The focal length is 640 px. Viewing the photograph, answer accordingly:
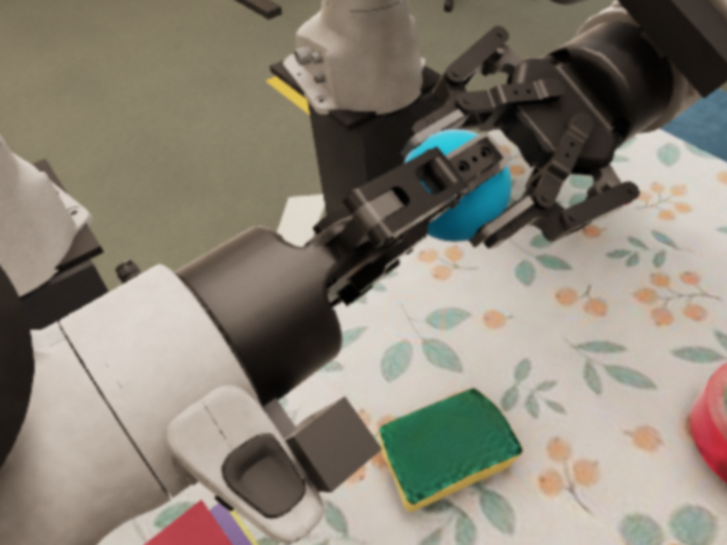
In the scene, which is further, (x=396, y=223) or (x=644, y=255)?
(x=644, y=255)

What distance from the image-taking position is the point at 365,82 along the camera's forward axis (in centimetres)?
81.0

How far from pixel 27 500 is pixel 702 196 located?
0.69m

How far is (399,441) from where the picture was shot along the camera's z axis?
1.651 feet

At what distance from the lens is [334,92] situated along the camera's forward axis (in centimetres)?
82.7

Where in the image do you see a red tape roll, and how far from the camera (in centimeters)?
(720, 447), 47.5 centimeters

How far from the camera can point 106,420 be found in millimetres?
238

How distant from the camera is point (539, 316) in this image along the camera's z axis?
0.60 metres

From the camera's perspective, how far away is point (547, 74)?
0.38 m

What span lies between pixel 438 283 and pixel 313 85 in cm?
39.3

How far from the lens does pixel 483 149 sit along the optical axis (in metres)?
0.32

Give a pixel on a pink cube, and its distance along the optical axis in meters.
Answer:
(188,544), 0.341 meters

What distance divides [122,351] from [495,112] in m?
0.24

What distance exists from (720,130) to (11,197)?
0.81 metres

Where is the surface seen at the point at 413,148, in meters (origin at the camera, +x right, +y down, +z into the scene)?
(0.028, -0.069, 0.345)

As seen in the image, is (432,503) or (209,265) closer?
(209,265)

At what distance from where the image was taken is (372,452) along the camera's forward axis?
25.6 cm

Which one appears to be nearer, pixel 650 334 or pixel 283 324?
pixel 283 324

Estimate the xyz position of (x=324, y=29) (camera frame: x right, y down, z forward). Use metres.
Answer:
(-0.050, -0.314, 0.800)
